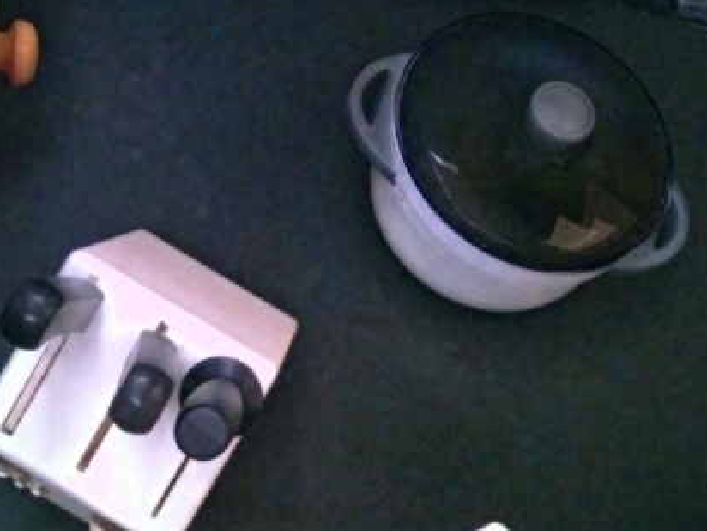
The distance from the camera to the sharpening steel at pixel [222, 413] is 30.7 centimeters.
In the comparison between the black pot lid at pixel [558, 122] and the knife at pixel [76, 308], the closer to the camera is the knife.
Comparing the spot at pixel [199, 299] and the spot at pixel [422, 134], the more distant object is the spot at pixel [422, 134].
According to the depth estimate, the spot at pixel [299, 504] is 49.0 centimeters from the camera.
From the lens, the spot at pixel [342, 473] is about 50.0 centimeters away.
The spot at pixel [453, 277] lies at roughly 52.5 centimeters from the camera.
